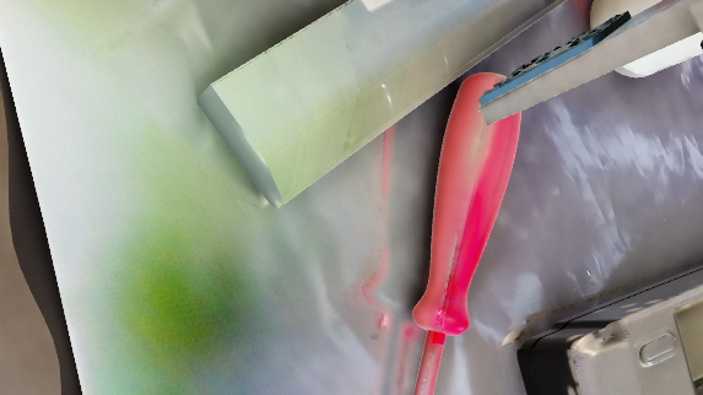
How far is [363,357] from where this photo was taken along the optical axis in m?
0.271

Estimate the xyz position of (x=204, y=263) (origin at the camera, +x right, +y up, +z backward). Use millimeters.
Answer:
(-49, -22, -254)

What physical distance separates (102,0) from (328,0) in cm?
8.1

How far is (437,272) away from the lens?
0.894 feet

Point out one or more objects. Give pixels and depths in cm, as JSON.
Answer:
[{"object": "laptop battery", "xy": [292, 112], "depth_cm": 25.4}, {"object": "red handled long screwdriver", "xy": [465, 151], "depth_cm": 27.7}]

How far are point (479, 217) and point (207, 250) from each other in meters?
0.097

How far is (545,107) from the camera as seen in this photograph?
12.88 inches

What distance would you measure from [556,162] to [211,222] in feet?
0.507

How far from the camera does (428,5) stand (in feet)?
0.932

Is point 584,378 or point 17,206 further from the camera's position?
point 17,206

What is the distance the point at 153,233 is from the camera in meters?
0.249

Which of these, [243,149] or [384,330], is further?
[384,330]

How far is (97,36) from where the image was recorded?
0.830 feet

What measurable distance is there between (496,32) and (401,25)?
0.153 feet

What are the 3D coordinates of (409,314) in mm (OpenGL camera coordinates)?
(22, -45, -282)

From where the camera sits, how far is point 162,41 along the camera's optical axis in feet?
0.858

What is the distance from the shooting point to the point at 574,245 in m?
0.321

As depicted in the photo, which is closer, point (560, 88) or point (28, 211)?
point (560, 88)
